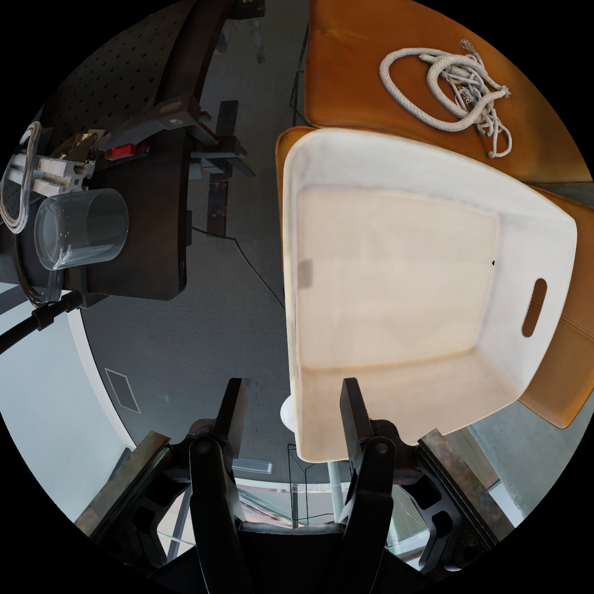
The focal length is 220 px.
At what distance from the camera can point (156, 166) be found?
0.144m

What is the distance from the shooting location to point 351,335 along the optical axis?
313 mm

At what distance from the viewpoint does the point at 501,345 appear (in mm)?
264

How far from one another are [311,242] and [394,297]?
0.470 ft

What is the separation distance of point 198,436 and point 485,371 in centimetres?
44.2

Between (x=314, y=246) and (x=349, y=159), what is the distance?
0.137 meters

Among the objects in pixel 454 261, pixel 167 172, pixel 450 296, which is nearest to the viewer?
pixel 167 172

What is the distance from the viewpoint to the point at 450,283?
28.9cm

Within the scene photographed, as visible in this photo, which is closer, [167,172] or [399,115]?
[167,172]

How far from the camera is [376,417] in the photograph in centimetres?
24.2

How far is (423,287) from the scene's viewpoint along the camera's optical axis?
11.41 inches

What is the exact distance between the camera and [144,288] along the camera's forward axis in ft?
0.598

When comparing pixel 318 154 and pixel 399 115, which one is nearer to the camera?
pixel 318 154

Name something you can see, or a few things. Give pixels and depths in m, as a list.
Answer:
- braided white rope [383, 74]: 0.177 m
- white storage box [458, 261]: 0.276 m
- clear cylindrical container [63, 223]: 0.086 m
- long white cord [492, 155]: 0.193 m
- thick white rope [459, 113]: 0.186 m

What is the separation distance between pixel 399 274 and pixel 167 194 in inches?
11.47

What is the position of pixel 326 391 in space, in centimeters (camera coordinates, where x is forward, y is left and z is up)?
(29.0, -4.2, -13.5)

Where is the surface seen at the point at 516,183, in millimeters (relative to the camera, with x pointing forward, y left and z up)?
(92, -172, 89)

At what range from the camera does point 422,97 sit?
191 millimetres
